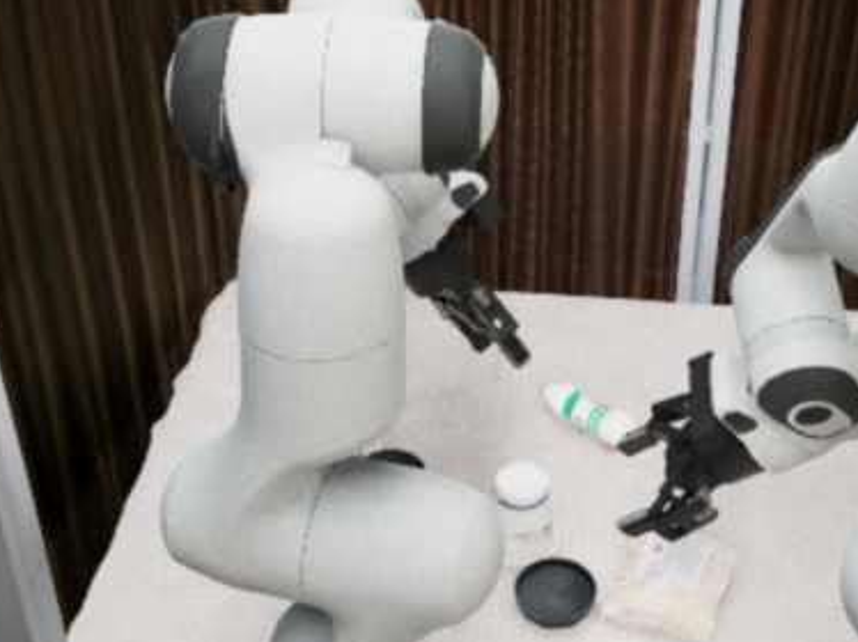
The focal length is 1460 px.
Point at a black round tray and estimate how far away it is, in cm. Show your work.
Position in the image: (558, 604)
Endpoints: (514, 593), (596, 593)
Size in the image = 596 - 514 = 82 px
Physical size: about 8.2 cm
Depth = focal length * physical size / size in the image = 1460 * 8.2 / 82 = 146.0 cm
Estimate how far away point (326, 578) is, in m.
1.02
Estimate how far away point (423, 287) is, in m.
1.48
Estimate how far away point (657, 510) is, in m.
1.38
